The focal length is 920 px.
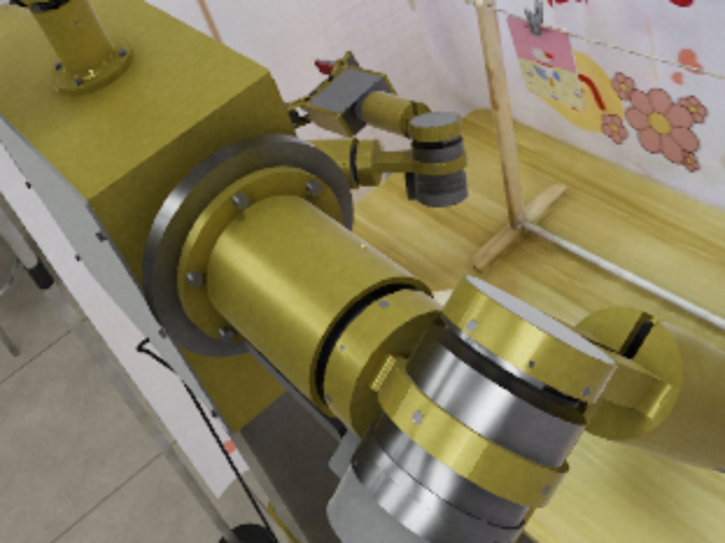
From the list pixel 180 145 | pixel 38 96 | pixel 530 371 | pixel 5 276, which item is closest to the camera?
pixel 530 371

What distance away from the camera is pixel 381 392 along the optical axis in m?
0.530

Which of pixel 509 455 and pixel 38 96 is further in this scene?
pixel 38 96

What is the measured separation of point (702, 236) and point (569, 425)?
3.498 ft

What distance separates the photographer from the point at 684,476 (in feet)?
4.049

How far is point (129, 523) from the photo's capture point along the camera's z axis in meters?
2.260

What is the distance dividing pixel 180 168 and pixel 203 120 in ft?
0.127

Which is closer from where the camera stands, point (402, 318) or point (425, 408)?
point (425, 408)

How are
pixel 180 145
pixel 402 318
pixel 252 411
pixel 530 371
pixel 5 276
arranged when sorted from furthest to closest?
pixel 5 276 > pixel 252 411 > pixel 180 145 > pixel 402 318 > pixel 530 371

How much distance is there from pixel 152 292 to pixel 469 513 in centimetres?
25.8

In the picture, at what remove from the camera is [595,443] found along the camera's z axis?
4.231ft

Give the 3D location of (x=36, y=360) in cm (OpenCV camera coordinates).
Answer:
(-98.2, 26.8, 270.3)

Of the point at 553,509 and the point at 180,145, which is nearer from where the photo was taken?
the point at 180,145

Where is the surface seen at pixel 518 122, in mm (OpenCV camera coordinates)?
(290, -282, 1744)

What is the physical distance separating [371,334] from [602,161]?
1184 mm

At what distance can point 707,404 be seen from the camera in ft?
1.936

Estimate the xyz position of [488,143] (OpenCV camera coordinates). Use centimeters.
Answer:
(23.1, -24.1, 172.7)

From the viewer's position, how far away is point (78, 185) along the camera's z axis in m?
0.612

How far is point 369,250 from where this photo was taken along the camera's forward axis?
593 mm

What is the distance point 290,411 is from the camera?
982mm

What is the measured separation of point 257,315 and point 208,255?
0.212 ft

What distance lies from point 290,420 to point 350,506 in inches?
18.88

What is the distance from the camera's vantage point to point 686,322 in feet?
4.520
